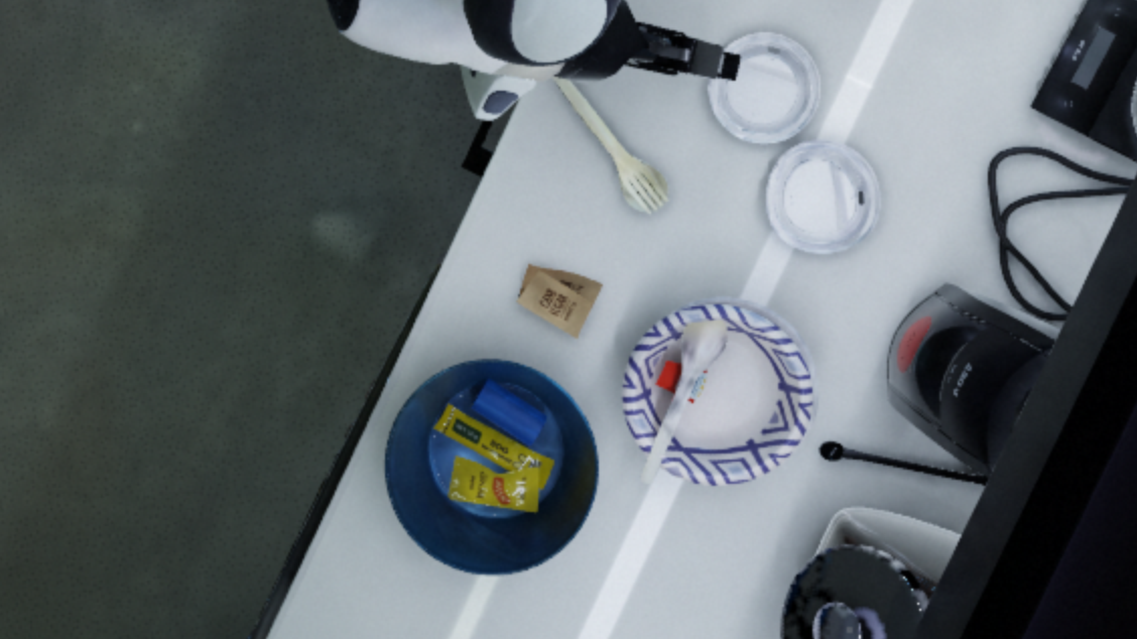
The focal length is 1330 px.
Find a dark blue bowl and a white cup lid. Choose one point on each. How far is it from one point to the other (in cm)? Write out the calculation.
Dark blue bowl: at (531, 533), depth ~ 111.8 cm
White cup lid: at (775, 115), depth ~ 113.2 cm
Difference across the image ~ 40.7 cm
Depth difference = 113.2 - 111.8 = 1.4 cm
Total distance = sqrt(difference across the image**2 + depth difference**2) = sqrt(40.7**2 + 1.4**2) = 40.7 cm
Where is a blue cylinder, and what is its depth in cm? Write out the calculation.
Location: (500, 400)
Opposite edges: (480, 392), (540, 432)
Size in pixels = sqrt((540 - 480)**2 + (432 - 392)**2) = 72 px
Physical size ~ 6.0 cm
Depth = focal length * physical size / size in pixels = 1330 * 6.0 / 72 = 110.8 cm
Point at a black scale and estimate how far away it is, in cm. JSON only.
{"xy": [1087, 61], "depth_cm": 109.9}
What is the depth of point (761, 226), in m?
1.136
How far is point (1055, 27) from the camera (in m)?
1.118
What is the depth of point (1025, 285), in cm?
112.1
